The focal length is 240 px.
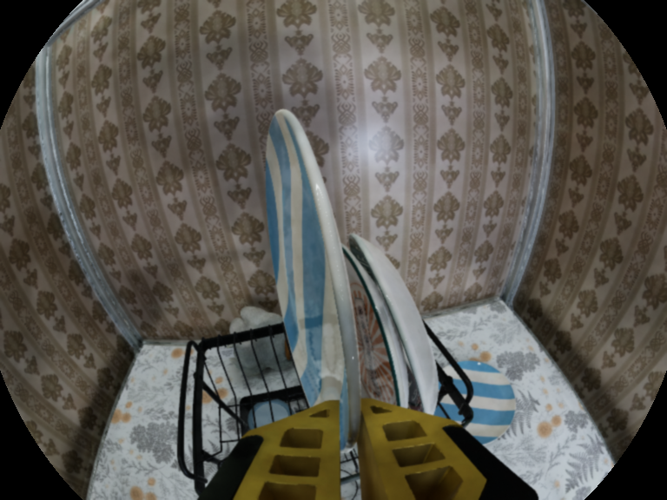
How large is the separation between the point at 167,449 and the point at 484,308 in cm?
86.6

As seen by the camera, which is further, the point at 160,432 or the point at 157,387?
the point at 157,387

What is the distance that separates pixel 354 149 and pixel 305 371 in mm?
370

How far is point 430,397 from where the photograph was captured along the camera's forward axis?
13.0 cm

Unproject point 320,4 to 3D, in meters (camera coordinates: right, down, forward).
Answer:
(-0.023, -0.423, 0.268)

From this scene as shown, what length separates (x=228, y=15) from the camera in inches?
10.05

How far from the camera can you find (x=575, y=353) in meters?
0.356

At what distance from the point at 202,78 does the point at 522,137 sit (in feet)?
2.255

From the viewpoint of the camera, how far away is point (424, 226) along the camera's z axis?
50.9 cm

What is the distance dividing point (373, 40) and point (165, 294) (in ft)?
2.397

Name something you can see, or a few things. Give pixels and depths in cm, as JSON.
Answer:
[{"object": "black dish rack", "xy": [198, 400], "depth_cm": 20.4}]

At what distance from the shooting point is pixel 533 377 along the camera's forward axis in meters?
0.375

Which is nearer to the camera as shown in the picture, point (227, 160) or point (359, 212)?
point (227, 160)

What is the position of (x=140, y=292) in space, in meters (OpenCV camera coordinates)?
(-0.523, 0.114, 0.510)

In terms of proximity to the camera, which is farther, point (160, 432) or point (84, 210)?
point (84, 210)

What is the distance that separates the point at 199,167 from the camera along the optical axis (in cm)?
39.4

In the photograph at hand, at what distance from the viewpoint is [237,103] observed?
0.348 metres

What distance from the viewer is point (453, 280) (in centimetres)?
59.9
